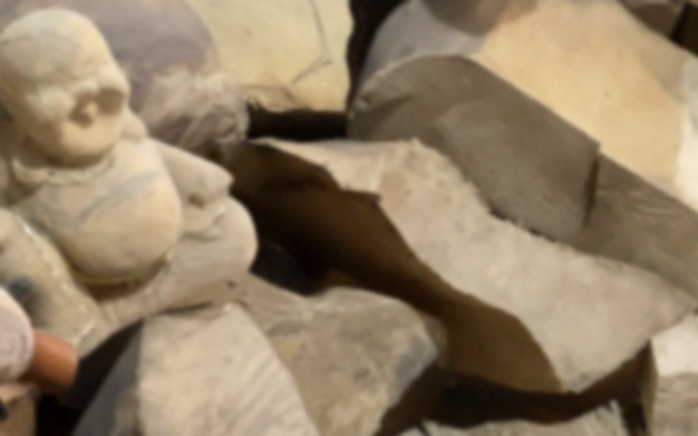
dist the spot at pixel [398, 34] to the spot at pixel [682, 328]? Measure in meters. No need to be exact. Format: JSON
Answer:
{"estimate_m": 0.3}
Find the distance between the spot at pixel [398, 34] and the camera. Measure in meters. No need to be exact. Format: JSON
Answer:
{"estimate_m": 1.3}
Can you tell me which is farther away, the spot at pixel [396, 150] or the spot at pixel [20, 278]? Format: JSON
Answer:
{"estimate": "spot at pixel [396, 150]"}
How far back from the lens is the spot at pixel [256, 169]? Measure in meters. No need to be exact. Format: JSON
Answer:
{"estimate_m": 1.3}
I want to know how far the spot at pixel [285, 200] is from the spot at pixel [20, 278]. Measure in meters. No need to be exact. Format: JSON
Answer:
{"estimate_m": 0.3}
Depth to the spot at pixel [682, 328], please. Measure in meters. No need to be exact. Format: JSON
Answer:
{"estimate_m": 1.2}
